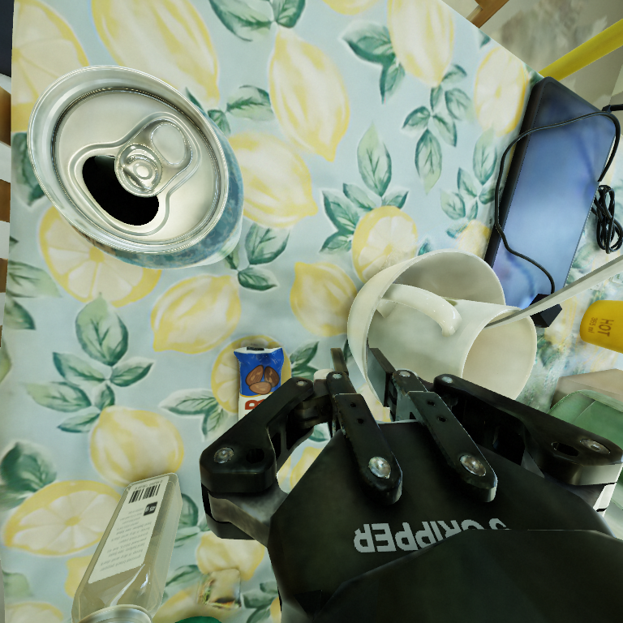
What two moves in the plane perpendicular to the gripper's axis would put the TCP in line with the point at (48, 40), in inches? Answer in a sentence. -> To line the gripper up with the point at (48, 40) in its own frame, it should move 7.5 in left and 7.9 in up.
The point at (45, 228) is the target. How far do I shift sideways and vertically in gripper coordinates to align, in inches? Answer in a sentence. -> The sideways and vertical offset from the gripper's axis to the point at (45, 228) is 8.3 in left and 3.6 in up.
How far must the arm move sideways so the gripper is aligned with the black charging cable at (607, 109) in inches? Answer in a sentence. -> To line the gripper up with the black charging cable at (607, 109), it needs to move 12.6 in right.
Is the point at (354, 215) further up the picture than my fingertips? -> Yes.
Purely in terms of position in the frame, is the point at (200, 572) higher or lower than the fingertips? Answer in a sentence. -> In the frame, the point at (200, 572) appears lower than the fingertips.
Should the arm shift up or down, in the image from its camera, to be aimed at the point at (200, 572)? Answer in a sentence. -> The gripper, to aim squarely at the point at (200, 572), must move in the image down.
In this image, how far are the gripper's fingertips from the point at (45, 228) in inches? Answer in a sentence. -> Right now, the point at (45, 228) is 9.1 in from the gripper tips.
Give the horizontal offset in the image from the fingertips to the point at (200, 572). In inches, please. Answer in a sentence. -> Compared with the fingertips, the point at (200, 572) sits off to the side by 5.8 in left.
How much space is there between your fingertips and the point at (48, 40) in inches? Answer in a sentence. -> From the fingertips, the distance to the point at (48, 40) comes to 11.0 in.
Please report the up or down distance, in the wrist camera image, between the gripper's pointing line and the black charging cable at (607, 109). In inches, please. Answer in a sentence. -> In the gripper frame, the black charging cable at (607, 109)'s up/down displacement from the approach line is 9.3 in up.
